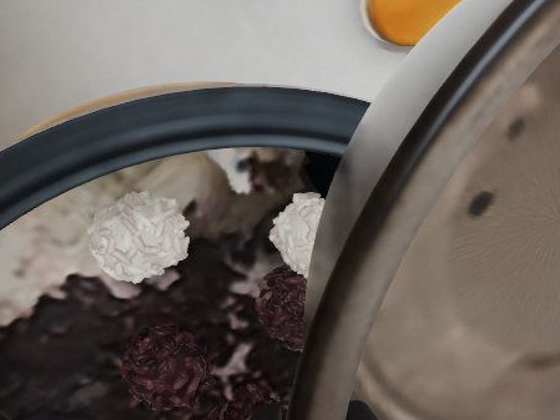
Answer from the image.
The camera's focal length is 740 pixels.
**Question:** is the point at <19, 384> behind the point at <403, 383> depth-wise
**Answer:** yes

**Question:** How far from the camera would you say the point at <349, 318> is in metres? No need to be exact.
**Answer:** 0.08

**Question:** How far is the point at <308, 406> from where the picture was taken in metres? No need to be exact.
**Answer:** 0.08

